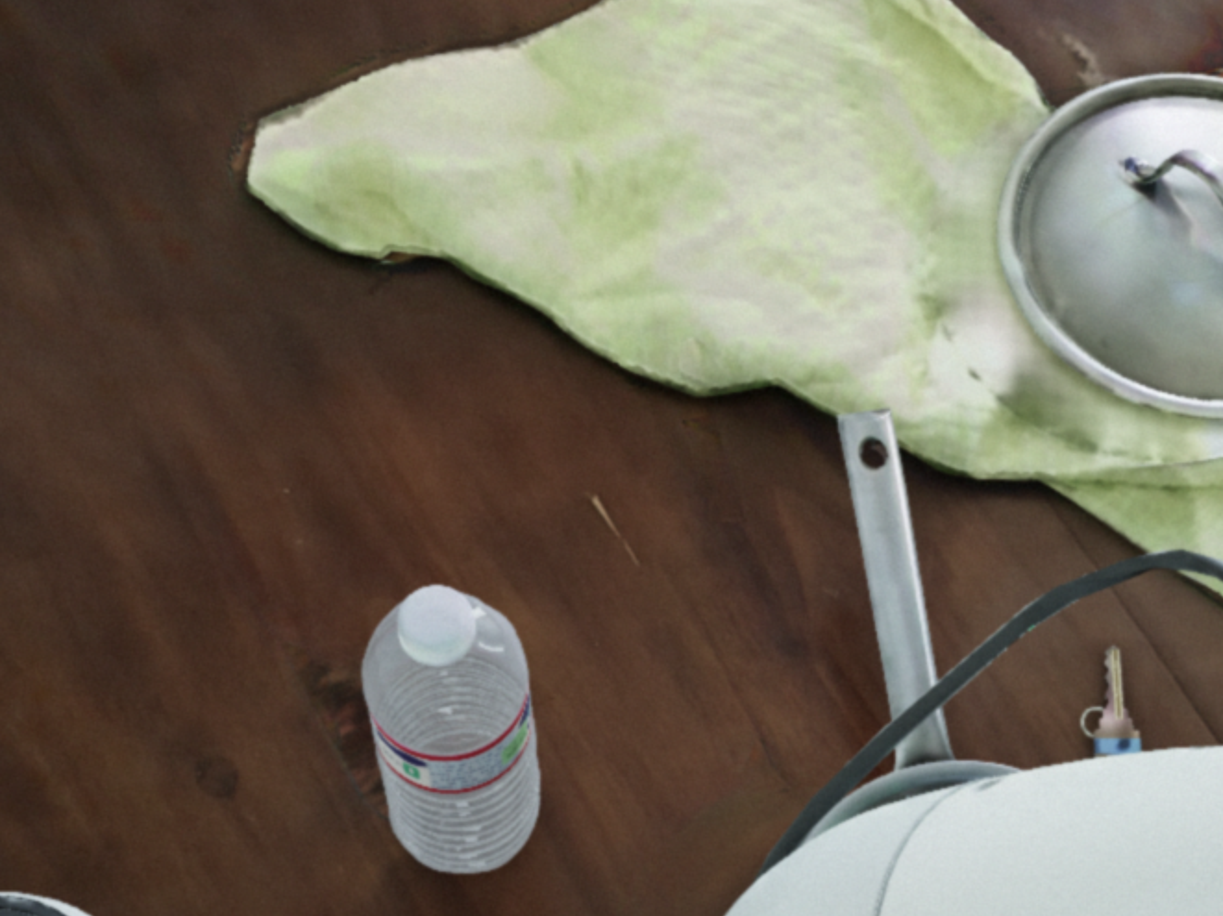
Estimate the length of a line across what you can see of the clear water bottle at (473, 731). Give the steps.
Actual size ≈ 6.3 cm
Edges: (375, 747), (534, 722)
Size in pixels = √((534 − 375)² + (747 − 722)²) = 161 px
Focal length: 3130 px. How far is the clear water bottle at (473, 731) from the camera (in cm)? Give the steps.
Distance from the camera = focal length × actual size ÷ size in pixels = 3130 × 6.3 ÷ 161 = 122.5 cm
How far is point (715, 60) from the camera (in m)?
1.522
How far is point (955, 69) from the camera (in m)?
1.525
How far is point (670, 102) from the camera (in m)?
1.508
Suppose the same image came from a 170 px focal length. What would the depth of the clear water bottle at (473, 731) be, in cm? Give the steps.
Distance from the camera = focal length × actual size ÷ size in pixels = 170 × 6.3 ÷ 161 = 6.7 cm
